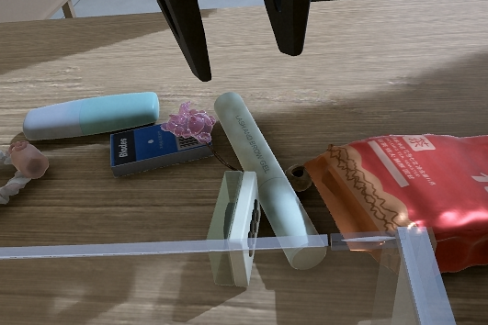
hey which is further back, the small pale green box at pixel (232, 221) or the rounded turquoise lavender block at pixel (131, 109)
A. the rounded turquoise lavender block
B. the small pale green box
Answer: A
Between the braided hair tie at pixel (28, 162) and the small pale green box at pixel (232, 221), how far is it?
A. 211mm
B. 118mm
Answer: B
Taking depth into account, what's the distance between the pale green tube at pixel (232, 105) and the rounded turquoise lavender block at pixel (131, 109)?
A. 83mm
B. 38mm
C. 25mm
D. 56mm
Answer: D
